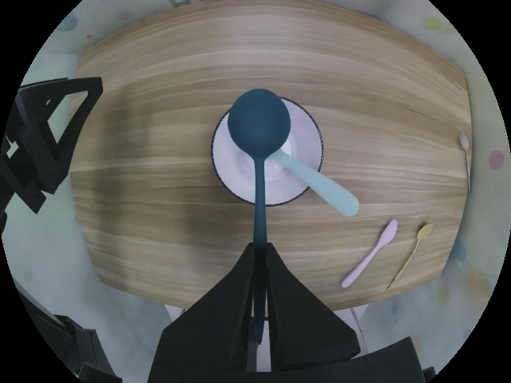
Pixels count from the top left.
In the wrist camera image, what side-to-side and up-down translation aligns the tool tip with the mint green spoon located at x=335, y=199?
(1) 2.8in right, then 0.1in up
(2) 2.8in left, then 0.1in up
1
How far does the yellow spoon located at x=426, y=229 lie from the point of view of this shot?
(1) 9.5in
(2) 6.0in
1
From the wrist camera view, is the pink spoon located at x=386, y=234 on the gripper's left side?
(1) Yes
(2) No
2
Tell me how much farther the gripper must advance to line up with the mint green spoon located at x=335, y=199.
(1) 2.4in
(2) 1.6in
(3) 0.7in
(4) 1.0in
1
